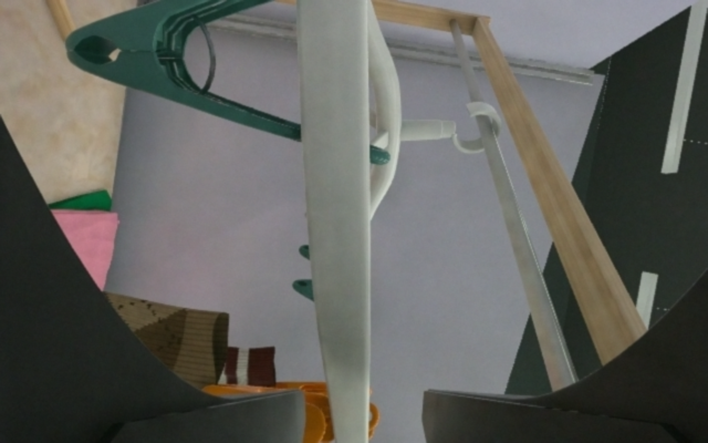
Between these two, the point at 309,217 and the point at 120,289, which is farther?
the point at 120,289

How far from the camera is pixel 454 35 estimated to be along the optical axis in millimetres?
430

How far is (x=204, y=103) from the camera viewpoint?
0.255 ft

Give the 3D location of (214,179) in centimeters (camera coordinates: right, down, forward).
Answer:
(-30.4, -9.0, 78.9)

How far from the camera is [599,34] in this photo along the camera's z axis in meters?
0.64

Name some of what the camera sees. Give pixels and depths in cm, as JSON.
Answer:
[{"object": "white hanger", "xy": [331, 182], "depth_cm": 8.0}, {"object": "wooden rack", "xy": [600, 294], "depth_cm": 17.1}, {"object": "green cloth", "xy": [82, 204], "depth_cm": 62.3}]

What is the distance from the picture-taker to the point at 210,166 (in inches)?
31.04

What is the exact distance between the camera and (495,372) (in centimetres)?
81.2

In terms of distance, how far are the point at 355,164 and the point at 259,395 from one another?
49 mm

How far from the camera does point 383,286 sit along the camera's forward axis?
792 millimetres

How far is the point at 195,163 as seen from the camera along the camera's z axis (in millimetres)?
788

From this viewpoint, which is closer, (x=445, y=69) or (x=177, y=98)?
(x=177, y=98)

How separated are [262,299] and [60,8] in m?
0.59

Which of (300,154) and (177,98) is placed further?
(300,154)

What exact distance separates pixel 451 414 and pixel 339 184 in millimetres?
57

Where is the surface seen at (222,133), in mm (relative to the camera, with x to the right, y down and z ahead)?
(-284, -191, 788)

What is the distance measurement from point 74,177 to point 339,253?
70.7 cm

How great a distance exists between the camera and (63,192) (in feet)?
1.94
